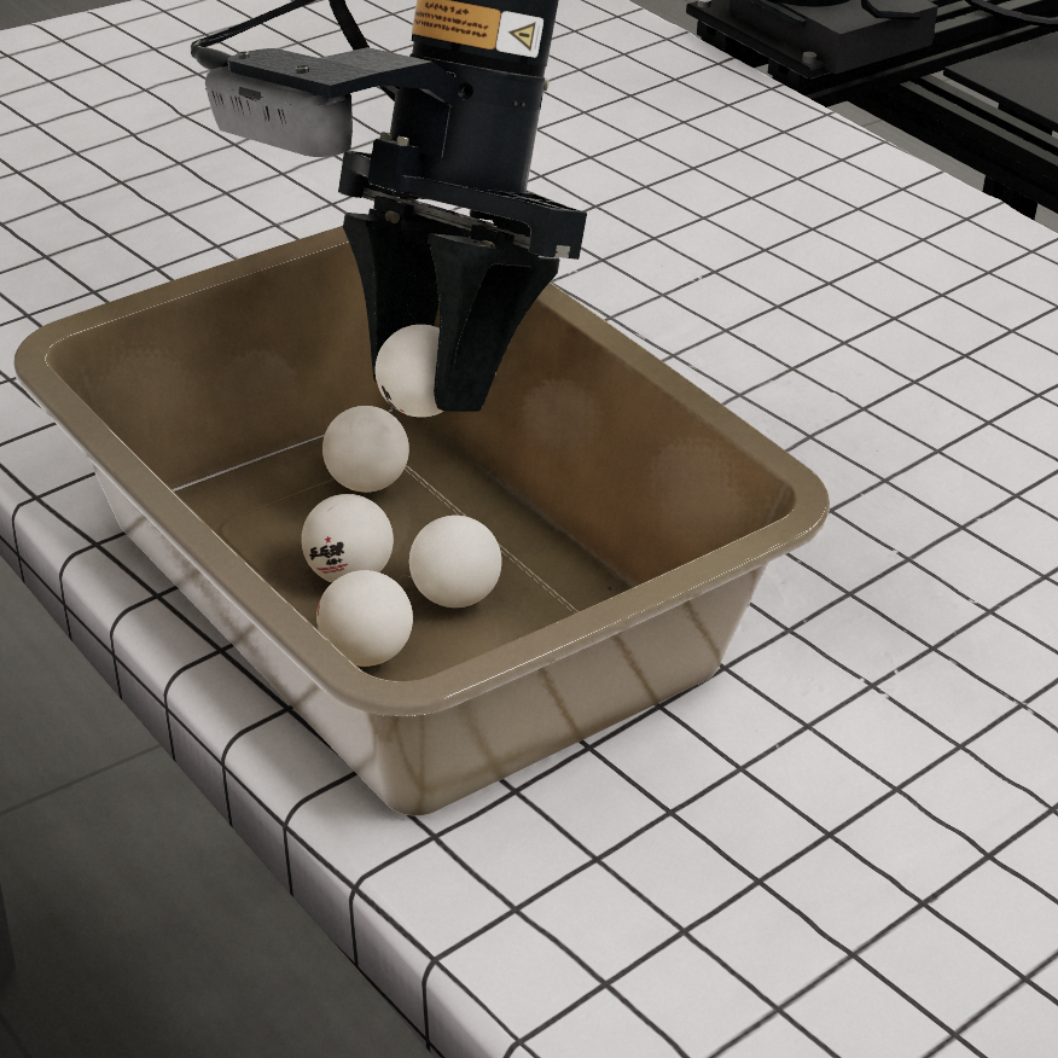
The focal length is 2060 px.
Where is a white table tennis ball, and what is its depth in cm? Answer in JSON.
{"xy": [344, 535], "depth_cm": 87.2}
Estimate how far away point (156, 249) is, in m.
1.131
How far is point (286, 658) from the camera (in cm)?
80.0
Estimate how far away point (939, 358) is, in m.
1.068
